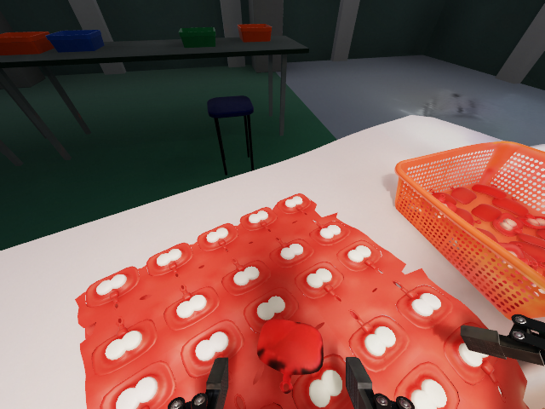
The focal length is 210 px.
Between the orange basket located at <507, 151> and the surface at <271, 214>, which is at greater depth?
the orange basket located at <507, 151>
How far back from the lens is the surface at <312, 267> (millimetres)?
234 mm
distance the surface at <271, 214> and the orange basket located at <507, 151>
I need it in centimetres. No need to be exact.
50 cm
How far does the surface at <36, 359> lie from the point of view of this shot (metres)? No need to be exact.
0.25 m
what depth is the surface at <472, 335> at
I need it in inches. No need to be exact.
5 in
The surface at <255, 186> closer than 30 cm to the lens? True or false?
false
